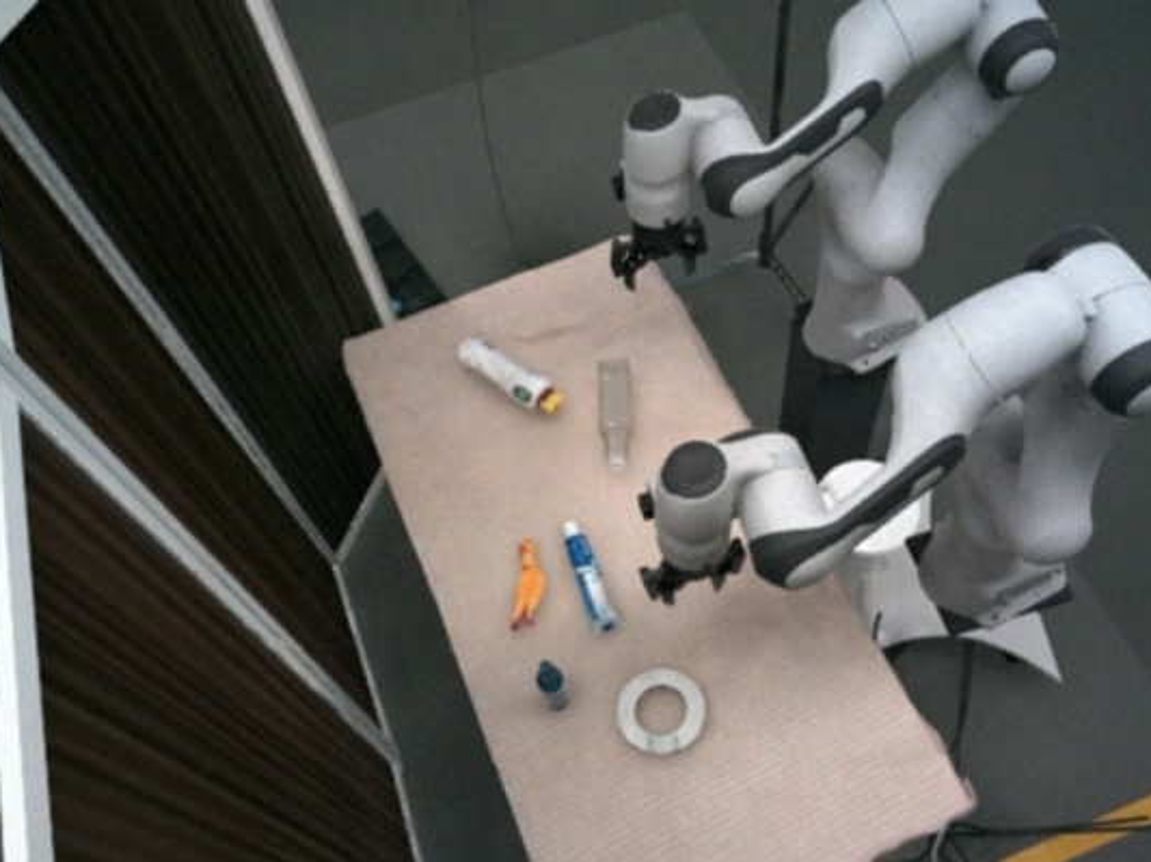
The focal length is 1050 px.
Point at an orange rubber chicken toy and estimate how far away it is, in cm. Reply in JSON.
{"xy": [525, 549], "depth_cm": 173.8}
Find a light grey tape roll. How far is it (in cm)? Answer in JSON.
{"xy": [646, 744], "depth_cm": 156.5}
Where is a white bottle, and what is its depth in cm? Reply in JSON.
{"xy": [497, 368], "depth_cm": 188.7}
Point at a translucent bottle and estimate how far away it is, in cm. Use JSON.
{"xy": [607, 383], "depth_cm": 184.8}
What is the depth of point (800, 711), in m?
1.585
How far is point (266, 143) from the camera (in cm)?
181.5
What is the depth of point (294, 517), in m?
2.212
